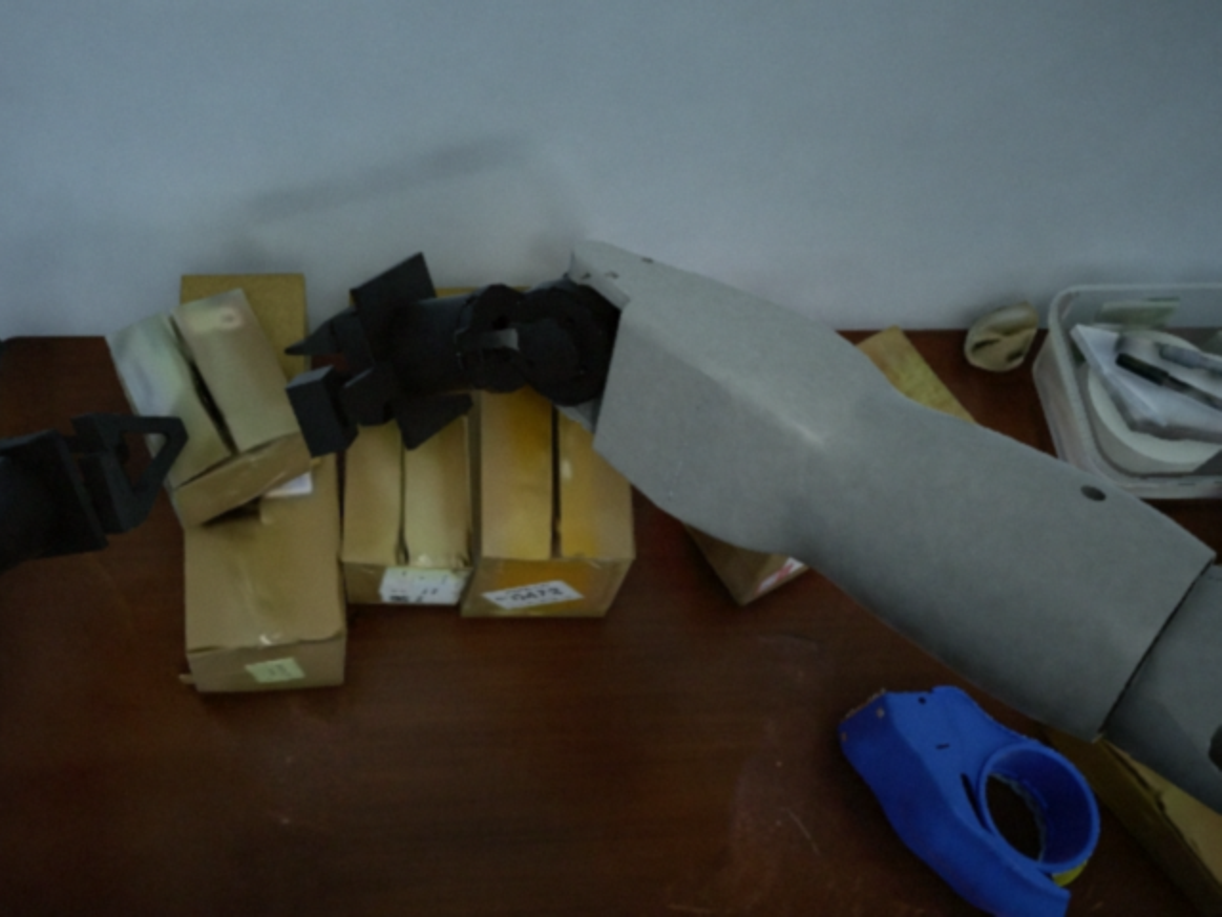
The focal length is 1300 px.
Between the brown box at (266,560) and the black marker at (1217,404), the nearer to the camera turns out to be the brown box.
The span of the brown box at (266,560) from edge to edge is 0.10 m.
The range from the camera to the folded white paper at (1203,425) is 0.95 m.
